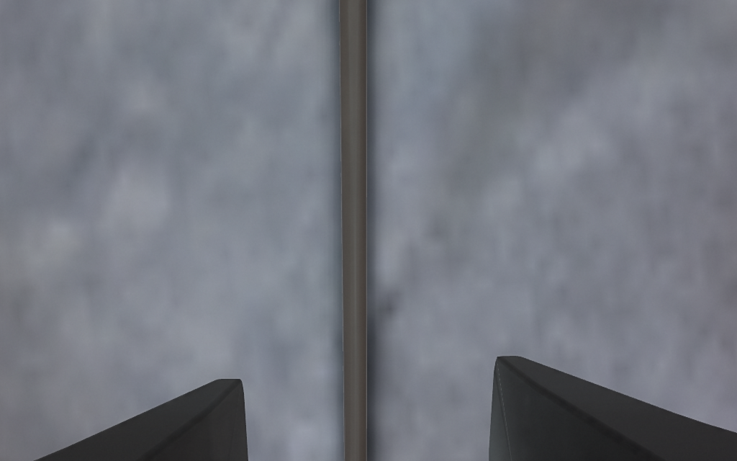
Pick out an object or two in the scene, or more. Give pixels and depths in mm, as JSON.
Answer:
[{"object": "chopstick", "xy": [357, 202], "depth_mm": 145}]

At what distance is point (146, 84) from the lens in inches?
5.88

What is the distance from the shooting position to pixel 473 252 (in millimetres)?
151

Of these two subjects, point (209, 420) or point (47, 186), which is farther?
point (47, 186)

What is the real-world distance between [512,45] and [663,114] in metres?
0.03

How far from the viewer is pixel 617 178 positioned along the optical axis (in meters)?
0.15

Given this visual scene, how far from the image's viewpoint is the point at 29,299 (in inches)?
5.93

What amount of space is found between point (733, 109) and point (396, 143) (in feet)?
0.22

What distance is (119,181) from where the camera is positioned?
15.0cm

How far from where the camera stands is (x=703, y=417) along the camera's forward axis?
0.15 metres

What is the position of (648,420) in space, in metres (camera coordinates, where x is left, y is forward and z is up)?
(-0.018, 0.047, -0.012)

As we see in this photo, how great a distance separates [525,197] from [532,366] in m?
0.09

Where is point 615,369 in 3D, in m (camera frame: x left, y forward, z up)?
(-0.050, 0.153, -0.028)

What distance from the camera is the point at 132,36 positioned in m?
0.15

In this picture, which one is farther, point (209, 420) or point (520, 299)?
point (520, 299)

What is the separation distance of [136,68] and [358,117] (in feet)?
0.15

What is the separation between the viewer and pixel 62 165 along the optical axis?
150mm
